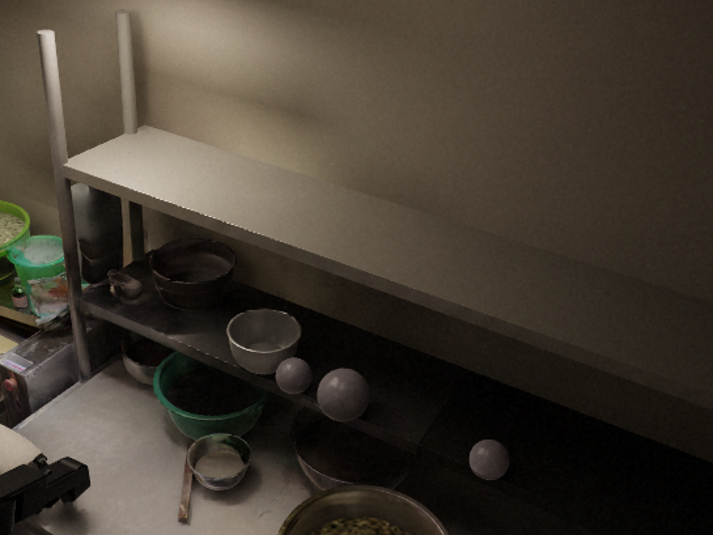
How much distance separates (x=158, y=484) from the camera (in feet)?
7.644

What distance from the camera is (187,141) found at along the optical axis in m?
2.478

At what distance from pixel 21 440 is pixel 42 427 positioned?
20.2 cm

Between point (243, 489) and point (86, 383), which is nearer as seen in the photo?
point (243, 489)

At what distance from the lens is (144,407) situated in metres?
2.593

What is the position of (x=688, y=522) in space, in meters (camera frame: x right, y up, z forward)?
(0.801, -0.615, 1.942)

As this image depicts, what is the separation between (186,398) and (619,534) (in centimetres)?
132.6

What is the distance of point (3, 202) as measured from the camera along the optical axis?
301.7 centimetres

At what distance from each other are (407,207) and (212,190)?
539mm

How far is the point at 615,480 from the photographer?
2.041 m

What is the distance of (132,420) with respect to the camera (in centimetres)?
254.0

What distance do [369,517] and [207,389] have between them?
68.5 cm

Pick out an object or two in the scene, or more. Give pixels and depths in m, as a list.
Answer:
- metal shelf rack (527, 302): 1.864 m
- pale grey sphere (344, 400): 2.077 m
- dark deep pan (181, 298): 2.478 m

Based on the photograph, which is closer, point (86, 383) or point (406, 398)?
point (406, 398)

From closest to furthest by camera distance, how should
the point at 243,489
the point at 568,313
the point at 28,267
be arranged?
the point at 568,313
the point at 243,489
the point at 28,267

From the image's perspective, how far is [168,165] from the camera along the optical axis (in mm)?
2329

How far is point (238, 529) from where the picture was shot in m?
2.219

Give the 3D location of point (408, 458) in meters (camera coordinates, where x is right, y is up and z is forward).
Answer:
(0.155, -0.566, 2.395)
